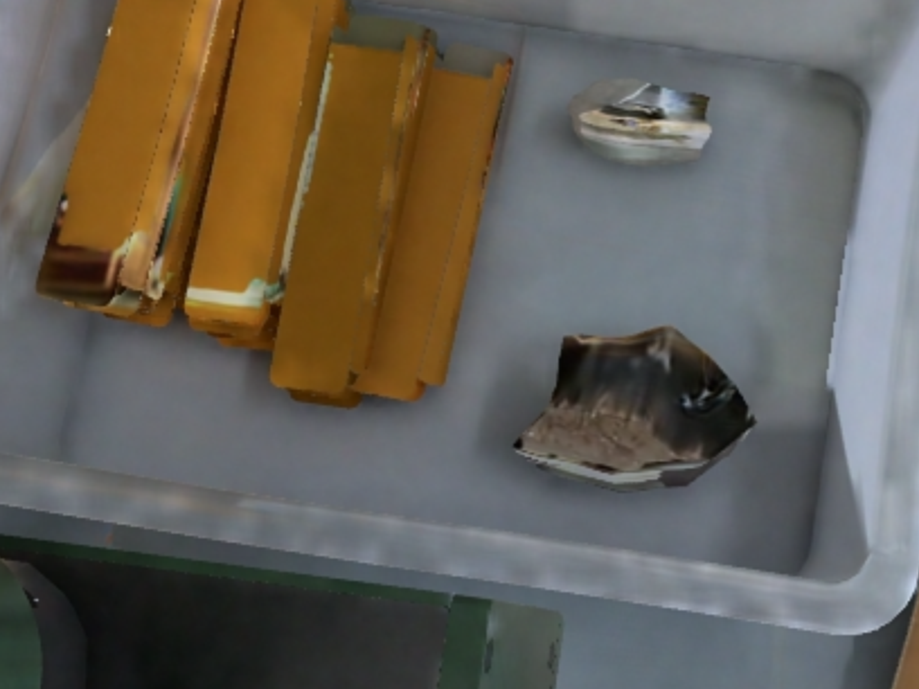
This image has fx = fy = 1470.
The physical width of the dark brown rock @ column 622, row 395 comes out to 64 mm.
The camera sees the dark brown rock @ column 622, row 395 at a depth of 462 mm.
